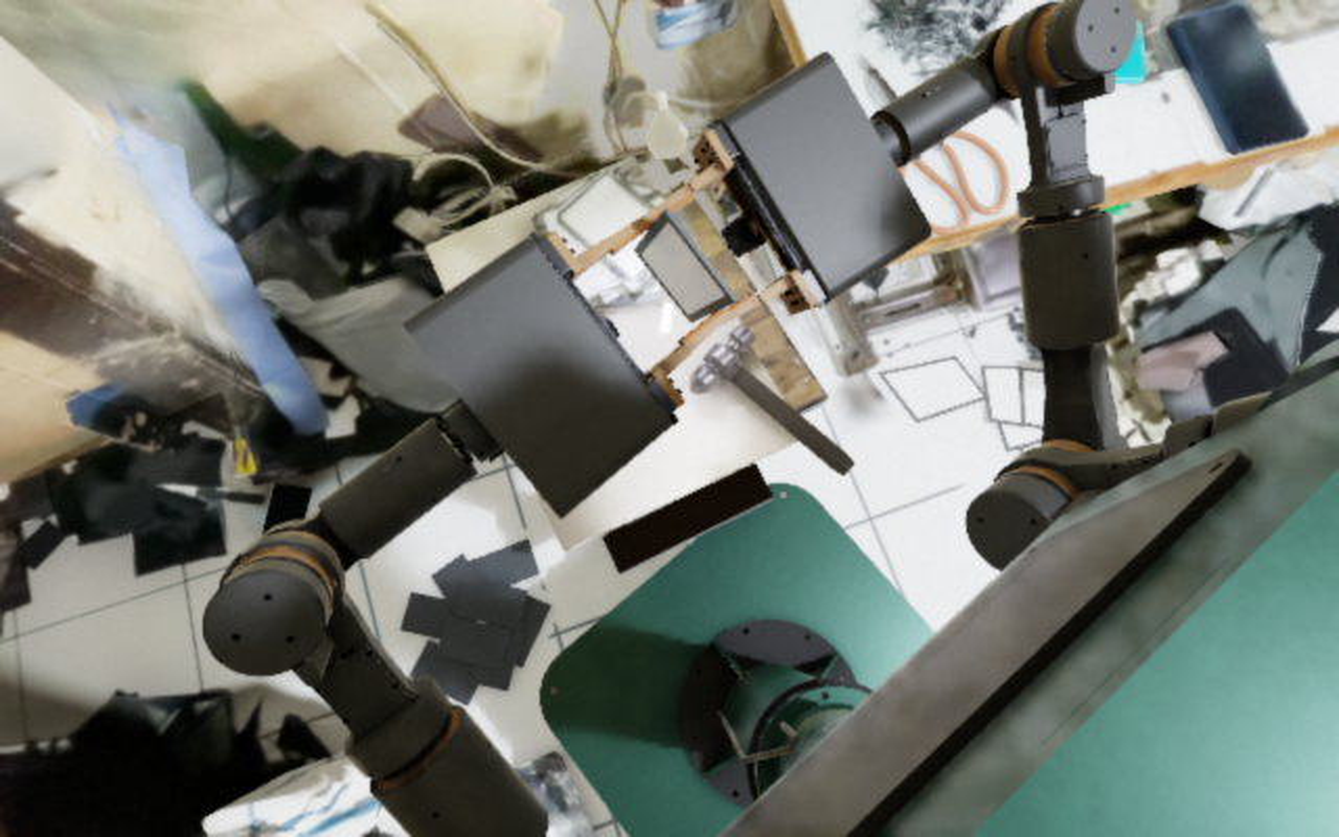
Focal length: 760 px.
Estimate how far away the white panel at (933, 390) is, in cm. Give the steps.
Physical size ≈ 10.3 cm
Opposite edges: (924, 362), (941, 413)
Apparent size = sqrt((941 - 924)^2 + (413 - 362)^2) = 54 px
Depth = focal length * physical size / apparent size = 760 * 10.3 / 54 = 145.0 cm
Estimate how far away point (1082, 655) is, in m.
0.169
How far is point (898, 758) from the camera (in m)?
0.197
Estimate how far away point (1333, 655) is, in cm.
13.8
